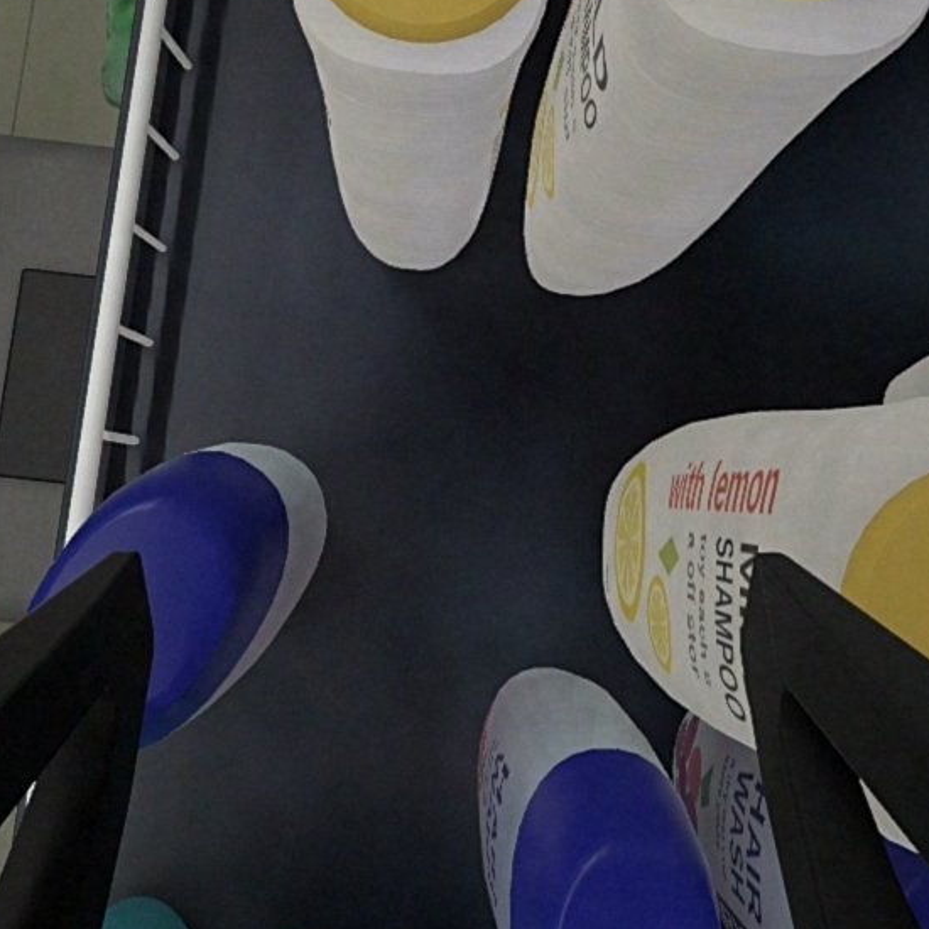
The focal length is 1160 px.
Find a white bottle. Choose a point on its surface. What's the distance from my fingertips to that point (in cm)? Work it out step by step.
Where the fingertips would meet: at (447, 595), depth ≈ 12.8 cm
White bottle: at (406, 211), depth ≈ 26.6 cm
Ahead = object depth - fingertip depth = 26.6 - 12.8 = 13.8 cm
Right of the fingertips ≈ -0.9 cm
Down from the fingertips ≈ -5.9 cm
Distance = √(ahead² + right² + down²) = √(13.8² + (-0.9)² + (-5.9)²) = 15.0 cm
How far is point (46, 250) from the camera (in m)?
1.119
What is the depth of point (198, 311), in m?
0.367
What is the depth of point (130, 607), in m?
0.121
